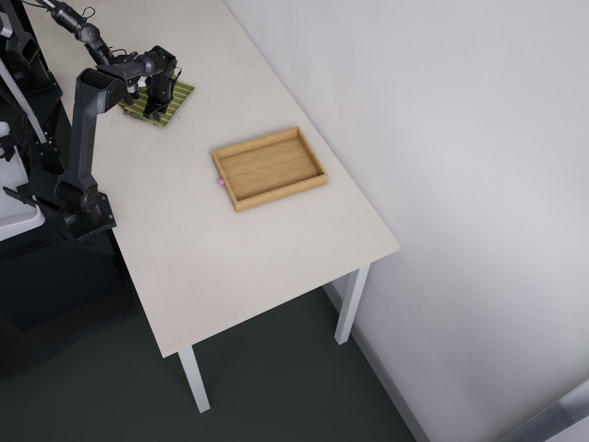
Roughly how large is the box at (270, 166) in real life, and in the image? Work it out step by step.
Actual span ≈ 30.5 cm
Opposite edges: (219, 183), (314, 152)
Apparent span = sqrt((314 - 219)^2 + (183 - 152)^2) = 100 px
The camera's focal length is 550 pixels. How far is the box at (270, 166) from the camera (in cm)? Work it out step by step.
Depth = focal length * actual span / apparent span = 550 * 30.5 / 100 = 167.8 cm
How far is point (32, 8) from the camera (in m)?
2.070
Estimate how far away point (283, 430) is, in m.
1.952
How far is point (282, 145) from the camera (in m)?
1.720
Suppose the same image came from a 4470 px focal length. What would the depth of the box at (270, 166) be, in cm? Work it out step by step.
Depth = focal length * actual span / apparent span = 4470 * 30.5 / 100 = 1363.3 cm
